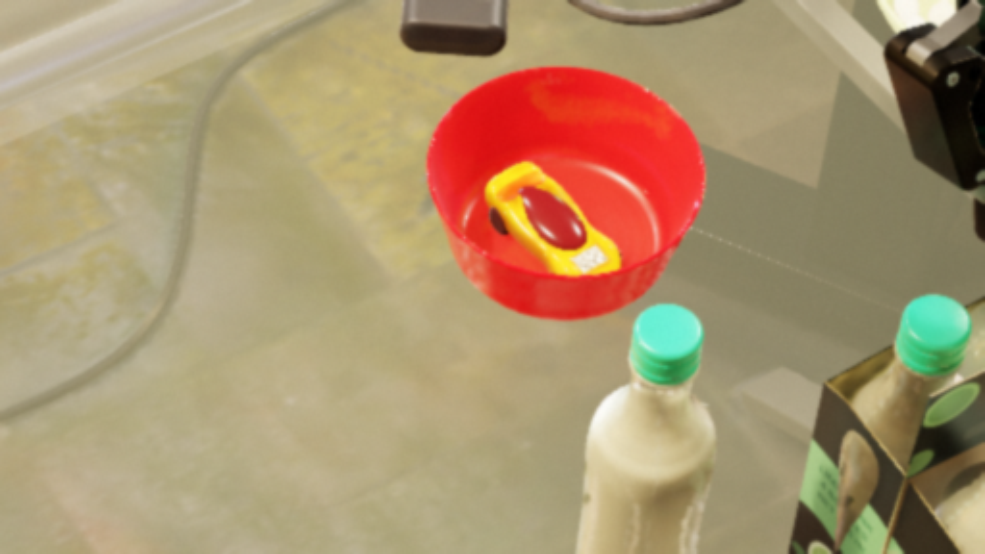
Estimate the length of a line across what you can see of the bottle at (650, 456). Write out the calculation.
Real span: about 4.9 cm
Edge pixels: (584, 450), (715, 462)
Span in the image = sqrt((715 - 584)^2 + (462 - 450)^2) = 132 px
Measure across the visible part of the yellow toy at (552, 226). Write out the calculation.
Real span: about 3.0 cm
Edge pixels: (529, 250), (575, 204)
Span in the image = sqrt((575 - 529)^2 + (250 - 204)^2) = 65 px
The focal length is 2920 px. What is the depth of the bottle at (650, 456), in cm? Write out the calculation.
Depth = focal length * real span / span in the image = 2920 * 4.9 / 132 = 108.4 cm
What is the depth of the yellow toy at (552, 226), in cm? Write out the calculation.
Depth = focal length * real span / span in the image = 2920 * 3.0 / 65 = 134.8 cm
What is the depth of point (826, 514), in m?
1.140
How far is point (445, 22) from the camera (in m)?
1.328
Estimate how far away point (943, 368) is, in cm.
105.3
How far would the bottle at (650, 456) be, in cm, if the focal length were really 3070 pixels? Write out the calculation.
Depth = focal length * real span / span in the image = 3070 * 4.9 / 132 = 114.0 cm
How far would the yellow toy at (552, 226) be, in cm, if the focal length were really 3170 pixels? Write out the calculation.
Depth = focal length * real span / span in the image = 3170 * 3.0 / 65 = 146.3 cm
